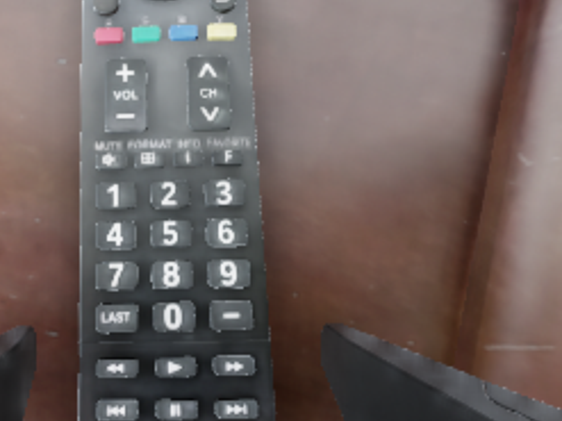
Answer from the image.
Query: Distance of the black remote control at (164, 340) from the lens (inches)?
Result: Close to 4.2 inches.
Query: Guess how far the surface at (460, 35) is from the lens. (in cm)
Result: About 17.8 centimetres.
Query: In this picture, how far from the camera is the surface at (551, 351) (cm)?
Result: 14.2 centimetres, roughly.
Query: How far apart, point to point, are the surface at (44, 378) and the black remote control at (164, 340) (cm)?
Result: ~4.6 centimetres
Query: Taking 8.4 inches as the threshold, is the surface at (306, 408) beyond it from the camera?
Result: No.
